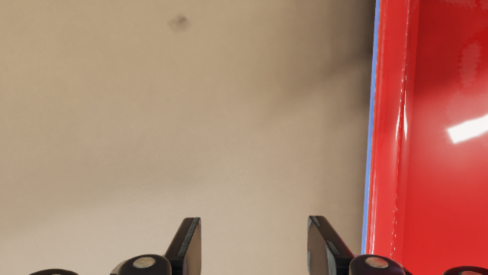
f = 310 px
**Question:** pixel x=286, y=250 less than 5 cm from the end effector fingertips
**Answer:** Nope

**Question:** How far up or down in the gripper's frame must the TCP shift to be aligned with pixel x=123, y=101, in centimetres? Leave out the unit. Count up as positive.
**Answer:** 5.5

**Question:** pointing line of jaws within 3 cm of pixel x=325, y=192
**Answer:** Nope

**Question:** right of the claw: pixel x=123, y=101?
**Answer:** Nope

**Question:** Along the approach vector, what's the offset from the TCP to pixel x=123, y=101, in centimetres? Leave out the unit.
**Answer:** 10.9

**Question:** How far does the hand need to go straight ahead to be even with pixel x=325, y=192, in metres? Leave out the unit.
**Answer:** 0.097

